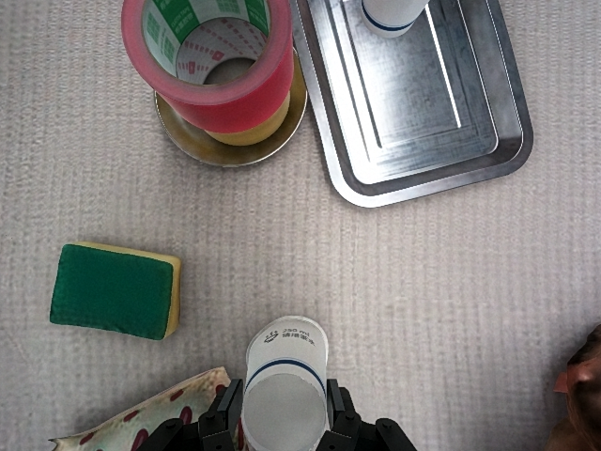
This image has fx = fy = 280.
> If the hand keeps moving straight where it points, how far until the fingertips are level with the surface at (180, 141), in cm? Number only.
5.6
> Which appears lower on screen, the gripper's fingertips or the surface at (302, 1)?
The gripper's fingertips.
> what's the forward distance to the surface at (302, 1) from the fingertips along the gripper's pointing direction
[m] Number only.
0.060
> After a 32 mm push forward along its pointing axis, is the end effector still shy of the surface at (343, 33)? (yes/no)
Yes.
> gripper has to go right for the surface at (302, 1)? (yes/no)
Yes.
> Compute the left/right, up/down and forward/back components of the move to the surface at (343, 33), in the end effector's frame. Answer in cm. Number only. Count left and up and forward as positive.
-5.2, 30.0, 6.6
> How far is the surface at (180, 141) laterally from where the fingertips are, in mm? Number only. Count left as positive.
97
